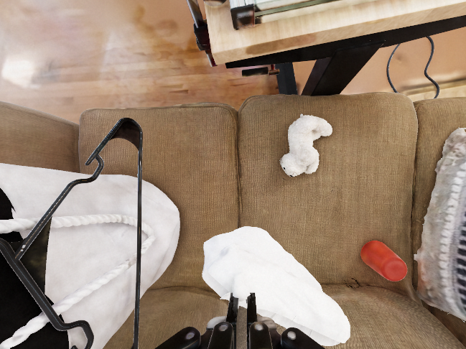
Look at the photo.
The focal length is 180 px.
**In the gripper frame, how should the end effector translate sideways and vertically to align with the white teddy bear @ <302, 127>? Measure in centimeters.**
Move the gripper 15cm right and 26cm up.

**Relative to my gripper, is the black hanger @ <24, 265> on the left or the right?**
The black hanger @ <24, 265>? left.

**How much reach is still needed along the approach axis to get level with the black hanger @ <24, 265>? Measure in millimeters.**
The black hanger @ <24, 265>: 34mm.

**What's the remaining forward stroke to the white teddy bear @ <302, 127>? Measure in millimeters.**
Roughly 286mm.

